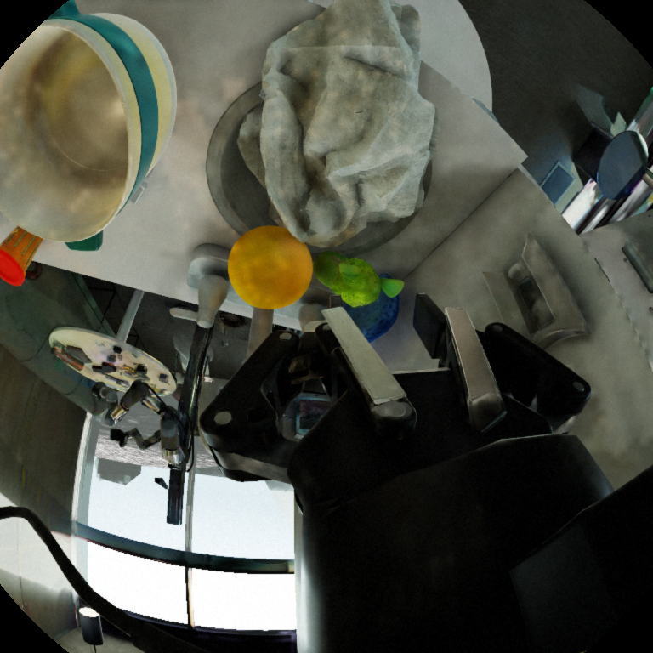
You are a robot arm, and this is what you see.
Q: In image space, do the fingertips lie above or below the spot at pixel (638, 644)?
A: above
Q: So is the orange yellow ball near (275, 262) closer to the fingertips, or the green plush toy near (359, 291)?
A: green plush toy
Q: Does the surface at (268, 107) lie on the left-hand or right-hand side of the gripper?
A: left
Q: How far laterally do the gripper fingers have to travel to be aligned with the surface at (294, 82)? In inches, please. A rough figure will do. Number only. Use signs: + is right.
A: -2
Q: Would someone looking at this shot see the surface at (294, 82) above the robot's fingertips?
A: yes
